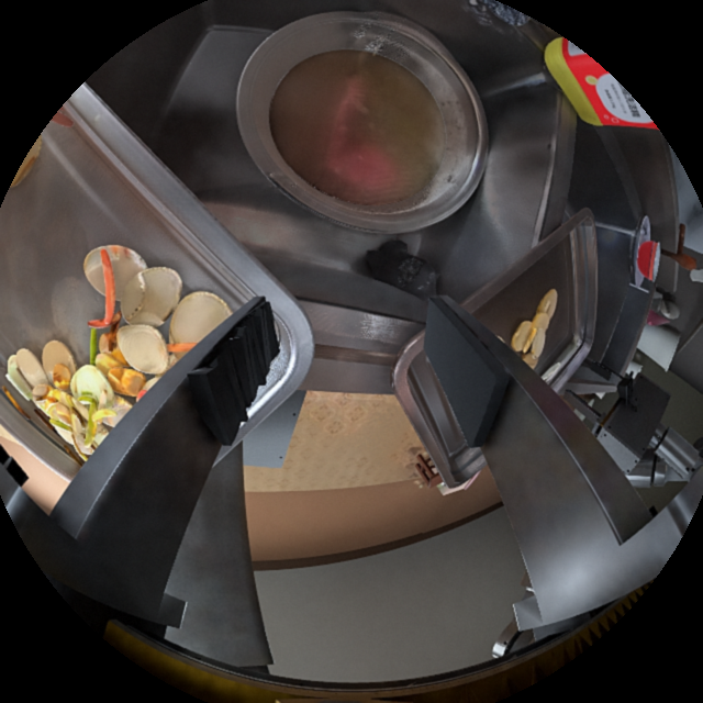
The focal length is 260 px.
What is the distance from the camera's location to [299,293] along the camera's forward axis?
0.624 ft

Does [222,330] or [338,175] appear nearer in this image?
[222,330]

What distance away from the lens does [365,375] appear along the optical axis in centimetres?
21.5

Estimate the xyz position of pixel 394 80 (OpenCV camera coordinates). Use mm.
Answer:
(69, -429, 251)

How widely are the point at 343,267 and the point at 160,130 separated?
402 mm

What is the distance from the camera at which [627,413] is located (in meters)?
0.23

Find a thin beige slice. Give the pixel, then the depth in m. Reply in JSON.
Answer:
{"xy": [163, 297], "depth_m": 0.127}

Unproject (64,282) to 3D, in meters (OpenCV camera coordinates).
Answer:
(-0.199, -0.047, 0.097)

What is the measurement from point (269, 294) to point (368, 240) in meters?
0.35

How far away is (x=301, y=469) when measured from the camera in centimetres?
150.7

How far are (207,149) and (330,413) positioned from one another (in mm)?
1272

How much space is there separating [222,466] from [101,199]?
45.6 centimetres

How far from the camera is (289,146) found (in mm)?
272

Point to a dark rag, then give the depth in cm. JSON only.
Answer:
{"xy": [383, 269], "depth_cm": 42.7}

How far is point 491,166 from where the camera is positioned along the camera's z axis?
0.28 meters

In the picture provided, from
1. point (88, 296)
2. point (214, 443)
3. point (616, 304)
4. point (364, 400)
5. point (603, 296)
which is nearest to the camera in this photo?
point (214, 443)

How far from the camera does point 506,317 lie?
245 millimetres

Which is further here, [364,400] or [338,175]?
[364,400]

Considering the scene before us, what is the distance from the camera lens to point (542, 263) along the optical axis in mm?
237

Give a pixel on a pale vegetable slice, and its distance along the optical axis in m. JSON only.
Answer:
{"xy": [196, 310], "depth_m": 0.141}
